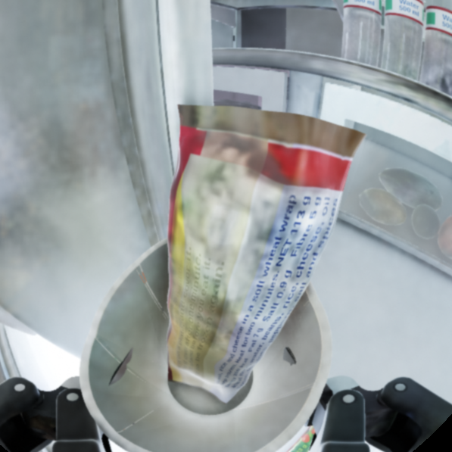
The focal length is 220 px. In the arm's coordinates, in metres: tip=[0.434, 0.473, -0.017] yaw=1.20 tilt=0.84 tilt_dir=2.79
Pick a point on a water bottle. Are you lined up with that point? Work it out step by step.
Water bottle: pixel (402, 54)
Where the gripper would land if lowered straight down: (212, 368)
Gap right in the image: about 0.264 m
Gap up in the image: about 0.231 m
Image right, in the arm's axes = (cos(yaw), sin(yaw)) = (cos(1.20), sin(1.20)) = (0.362, 0.932)
Image up, in the arm's axes = (-sin(yaw), cos(yaw)) = (-0.932, 0.362)
Move = gap right * image right + gap up * image up = 0.264 * (0.362, 0.932) + 0.231 * (-0.932, 0.362) = (-0.120, 0.330) m
New position = tip + move = (0.434, 0.473) + (-0.120, 0.330) = (0.314, 0.803) m
Distance to move = sqrt((-0.120)^2 + 0.330^2) = 0.351 m
Lined up (within 0.02 m)? 0.351 >= 0.02, so no
